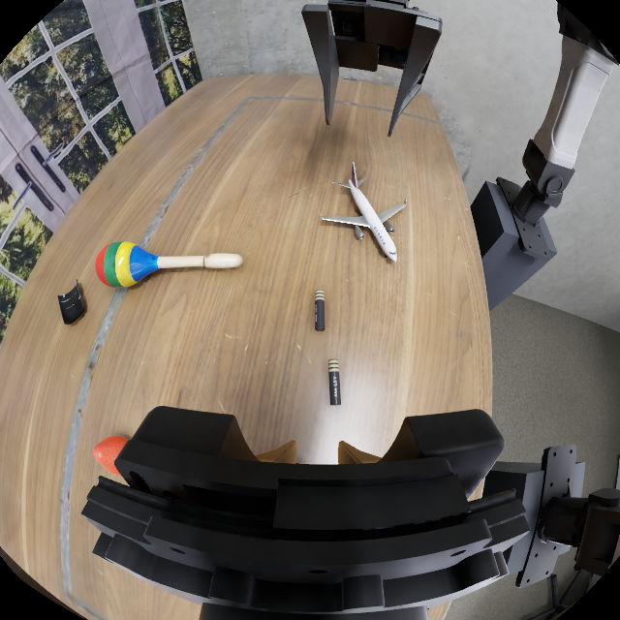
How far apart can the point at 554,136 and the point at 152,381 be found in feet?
1.980

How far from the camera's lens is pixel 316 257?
12.48 inches

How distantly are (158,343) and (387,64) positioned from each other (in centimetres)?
38.7

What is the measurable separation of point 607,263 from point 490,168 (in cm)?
99.0

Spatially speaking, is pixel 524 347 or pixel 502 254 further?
pixel 524 347

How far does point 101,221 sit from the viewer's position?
0.350m

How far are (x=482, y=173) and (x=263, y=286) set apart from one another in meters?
0.956

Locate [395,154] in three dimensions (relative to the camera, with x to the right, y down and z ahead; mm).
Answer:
(155, -281, 421)

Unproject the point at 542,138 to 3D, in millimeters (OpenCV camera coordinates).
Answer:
(347, -257, 243)

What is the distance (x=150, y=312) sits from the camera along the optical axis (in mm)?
283

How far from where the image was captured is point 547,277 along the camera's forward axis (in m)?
1.092

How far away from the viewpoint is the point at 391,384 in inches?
10.07

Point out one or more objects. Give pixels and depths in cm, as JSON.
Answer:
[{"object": "white toy airplane", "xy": [382, 238], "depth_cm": 30.5}, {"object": "battery cover", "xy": [74, 309], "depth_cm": 27.9}, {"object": "colorful maraca", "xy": [122, 268], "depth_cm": 25.6}]

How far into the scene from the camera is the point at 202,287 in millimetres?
298

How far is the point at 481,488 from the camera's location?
0.205m

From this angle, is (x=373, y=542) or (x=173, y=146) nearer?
(x=373, y=542)

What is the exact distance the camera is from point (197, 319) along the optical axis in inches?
11.05

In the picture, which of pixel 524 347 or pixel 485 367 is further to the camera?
pixel 524 347
